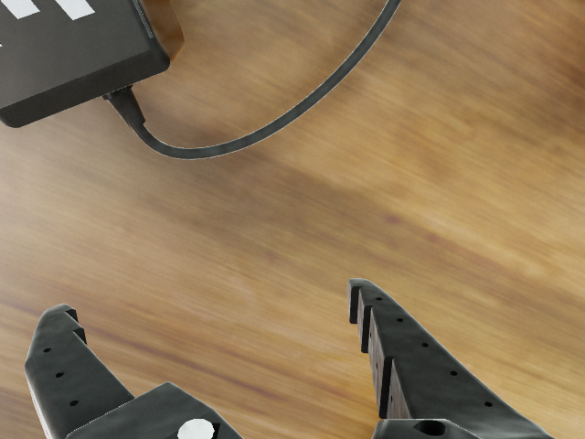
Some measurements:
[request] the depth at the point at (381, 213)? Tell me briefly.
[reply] The camera sees the point at (381, 213) at a depth of 8.0 in.
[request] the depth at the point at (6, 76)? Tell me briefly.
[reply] The camera sees the point at (6, 76) at a depth of 4.7 in.
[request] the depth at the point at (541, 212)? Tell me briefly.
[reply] The camera sees the point at (541, 212) at a depth of 8.0 in.
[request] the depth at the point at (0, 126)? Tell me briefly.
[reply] The camera sees the point at (0, 126) at a depth of 7.2 in.
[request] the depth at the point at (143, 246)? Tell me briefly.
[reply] The camera sees the point at (143, 246) at a depth of 8.1 in.
